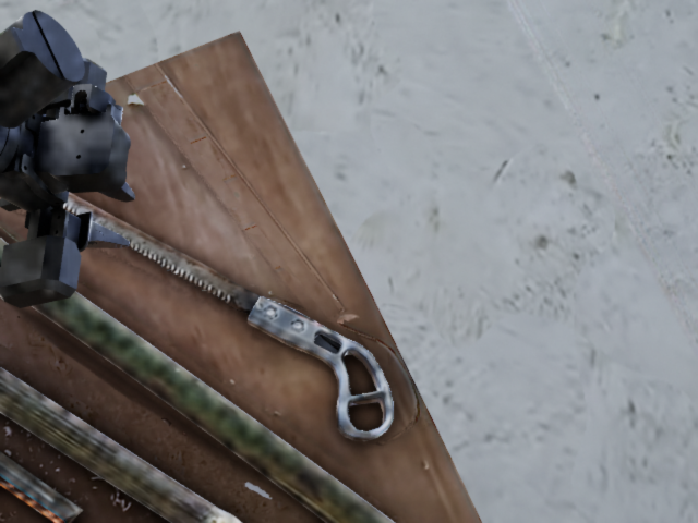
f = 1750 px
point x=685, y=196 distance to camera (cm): 235
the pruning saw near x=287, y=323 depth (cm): 138
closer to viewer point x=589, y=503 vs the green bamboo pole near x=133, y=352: green bamboo pole near x=133, y=352
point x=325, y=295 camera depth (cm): 141
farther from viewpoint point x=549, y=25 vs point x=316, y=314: point x=549, y=25
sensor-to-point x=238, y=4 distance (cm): 237
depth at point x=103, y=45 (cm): 233
